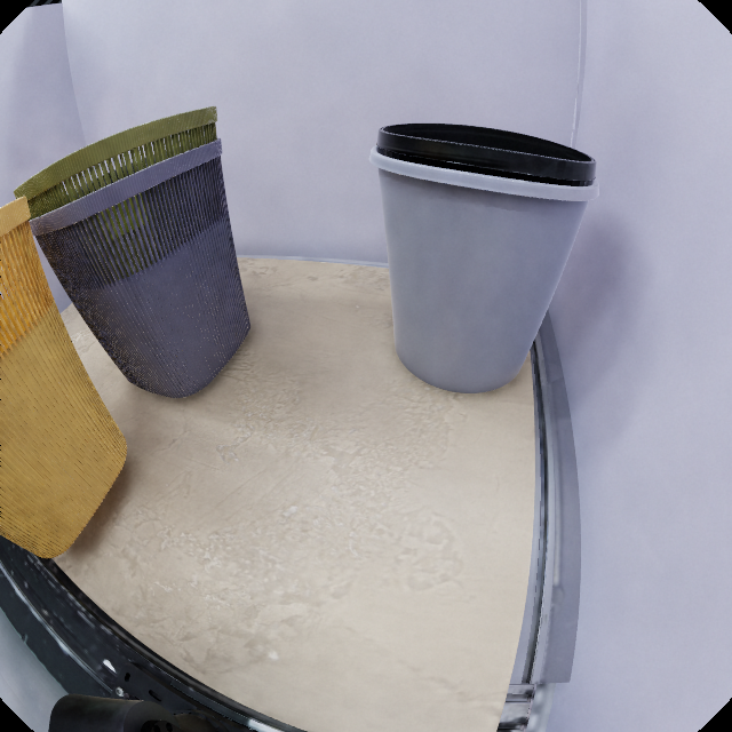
* **larger camera distance pixel (124, 550) or the green basket at (50, 182):** pixel (124, 550)
* **pixel (570, 574) distance to camera (mm):** 262
* **farthest of pixel (313, 6) and pixel (501, 275):** pixel (313, 6)
* **camera depth of the grey bin at (477, 255) (mm):** 275
* **pixel (166, 496) vs pixel (669, 365) farther:** pixel (166, 496)
